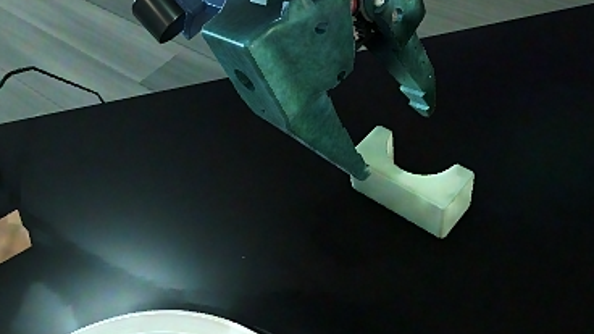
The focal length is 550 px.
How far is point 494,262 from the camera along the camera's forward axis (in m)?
0.268

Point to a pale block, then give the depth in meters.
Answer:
(454, 191), 0.265 meters

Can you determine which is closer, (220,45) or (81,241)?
(220,45)

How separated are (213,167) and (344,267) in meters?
0.109

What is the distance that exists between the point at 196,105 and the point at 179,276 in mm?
133

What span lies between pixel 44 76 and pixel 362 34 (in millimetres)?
1718

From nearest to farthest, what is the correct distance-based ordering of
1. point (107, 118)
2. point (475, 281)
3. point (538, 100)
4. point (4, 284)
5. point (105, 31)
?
point (475, 281) < point (4, 284) < point (538, 100) < point (107, 118) < point (105, 31)

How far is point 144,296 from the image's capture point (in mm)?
289

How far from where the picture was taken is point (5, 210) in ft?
1.128

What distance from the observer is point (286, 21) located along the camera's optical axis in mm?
170

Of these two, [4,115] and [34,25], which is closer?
[4,115]

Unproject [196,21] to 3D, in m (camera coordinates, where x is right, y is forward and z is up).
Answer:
(-0.044, 0.241, 0.063)

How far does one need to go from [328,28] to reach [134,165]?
21.4cm

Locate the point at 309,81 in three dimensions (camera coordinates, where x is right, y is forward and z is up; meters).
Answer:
(0.004, 0.185, 0.029)

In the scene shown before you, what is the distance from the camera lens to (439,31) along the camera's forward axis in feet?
5.120

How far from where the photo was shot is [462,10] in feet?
5.276

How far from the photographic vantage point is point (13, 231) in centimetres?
33.2

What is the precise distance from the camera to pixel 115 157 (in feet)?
1.178
